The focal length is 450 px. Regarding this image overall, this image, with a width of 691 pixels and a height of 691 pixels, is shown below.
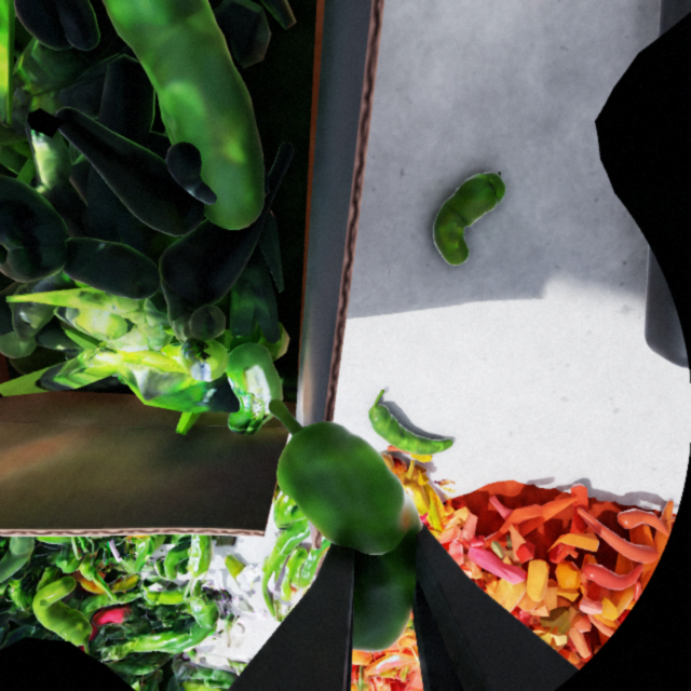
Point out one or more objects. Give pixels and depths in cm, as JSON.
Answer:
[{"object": "green pepper", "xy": [193, 58], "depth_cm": 14.6}]

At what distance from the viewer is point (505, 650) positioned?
2.81 inches

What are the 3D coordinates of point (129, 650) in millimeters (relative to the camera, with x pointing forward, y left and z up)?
(605, 289, -407)

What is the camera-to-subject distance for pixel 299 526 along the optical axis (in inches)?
21.84

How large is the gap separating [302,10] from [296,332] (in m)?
0.158

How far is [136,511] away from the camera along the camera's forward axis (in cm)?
19.0

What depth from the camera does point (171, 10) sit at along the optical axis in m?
0.142

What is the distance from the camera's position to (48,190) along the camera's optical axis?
0.201 m

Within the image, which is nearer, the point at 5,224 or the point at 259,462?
the point at 5,224

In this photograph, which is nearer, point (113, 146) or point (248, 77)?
point (113, 146)

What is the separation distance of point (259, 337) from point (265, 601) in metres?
0.513

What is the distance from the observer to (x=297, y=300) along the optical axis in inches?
10.25

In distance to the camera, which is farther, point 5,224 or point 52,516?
point 52,516

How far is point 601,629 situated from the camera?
50.0 cm

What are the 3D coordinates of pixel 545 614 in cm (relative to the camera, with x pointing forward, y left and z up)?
(50.9, -22.5, -30.2)

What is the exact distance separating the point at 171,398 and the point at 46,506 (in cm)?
6.8

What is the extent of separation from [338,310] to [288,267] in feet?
0.368

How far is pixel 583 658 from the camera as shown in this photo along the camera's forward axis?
49.6 cm
